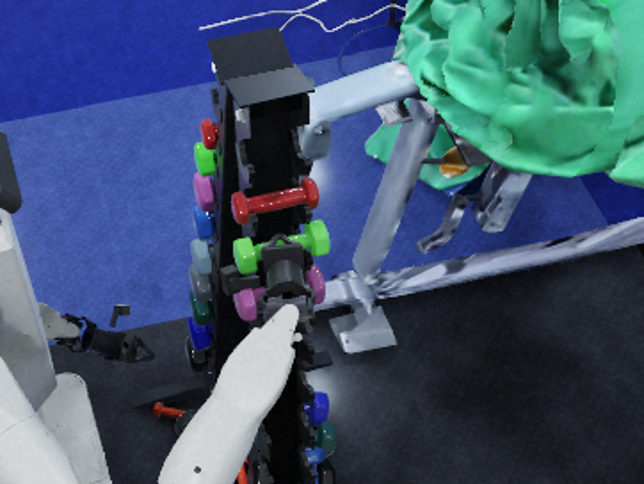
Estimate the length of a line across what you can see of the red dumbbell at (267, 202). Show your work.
True span: about 14.6 cm
Endpoints: (231, 210), (318, 191)
Span in the image = sqrt((318 - 231)^2 + (210 - 191)^2) = 89 px
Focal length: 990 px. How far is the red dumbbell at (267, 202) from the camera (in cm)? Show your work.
Depth = focal length * true span / span in the image = 990 * 14.6 / 89 = 162.4 cm
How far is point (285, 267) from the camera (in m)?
1.574
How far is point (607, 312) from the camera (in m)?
2.773
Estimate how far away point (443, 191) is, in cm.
303.2
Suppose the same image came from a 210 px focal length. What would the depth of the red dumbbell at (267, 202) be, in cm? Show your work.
Depth = focal length * true span / span in the image = 210 * 14.6 / 89 = 34.4 cm
